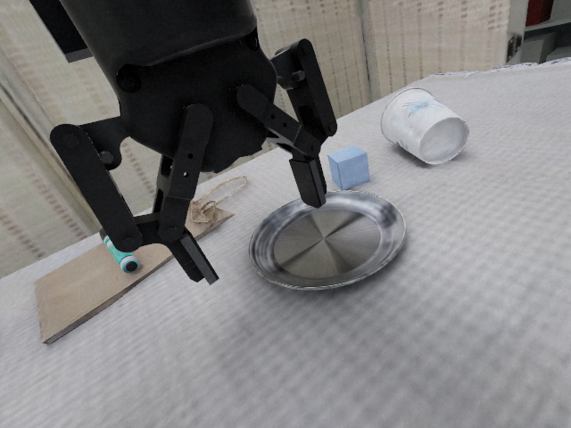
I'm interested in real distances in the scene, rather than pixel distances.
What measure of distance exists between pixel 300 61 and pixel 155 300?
0.220 m

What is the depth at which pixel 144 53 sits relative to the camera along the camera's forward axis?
0.310ft

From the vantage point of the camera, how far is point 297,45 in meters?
0.144

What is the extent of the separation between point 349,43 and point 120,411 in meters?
1.035

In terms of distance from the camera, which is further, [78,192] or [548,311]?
[78,192]

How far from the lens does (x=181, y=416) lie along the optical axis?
0.463 ft

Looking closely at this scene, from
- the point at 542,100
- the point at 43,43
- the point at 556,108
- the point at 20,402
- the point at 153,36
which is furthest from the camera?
the point at 43,43

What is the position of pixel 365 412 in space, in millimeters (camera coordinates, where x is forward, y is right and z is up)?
(121, 37, -93)

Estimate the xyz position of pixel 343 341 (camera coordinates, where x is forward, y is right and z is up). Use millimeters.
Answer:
(152, 34, -75)

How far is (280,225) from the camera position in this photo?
10.75 inches

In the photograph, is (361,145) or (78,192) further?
(78,192)

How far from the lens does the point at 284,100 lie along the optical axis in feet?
2.372

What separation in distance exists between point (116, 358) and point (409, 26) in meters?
1.035

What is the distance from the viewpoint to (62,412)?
0.533 feet

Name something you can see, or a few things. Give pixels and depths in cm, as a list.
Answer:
- plate [348,252]: 21.2 cm
- blue cube [349,164]: 28.8 cm
- white paper cup [426,131]: 27.1 cm

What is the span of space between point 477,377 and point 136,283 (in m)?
0.273

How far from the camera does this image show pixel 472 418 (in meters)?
0.109

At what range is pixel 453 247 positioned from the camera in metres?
0.189
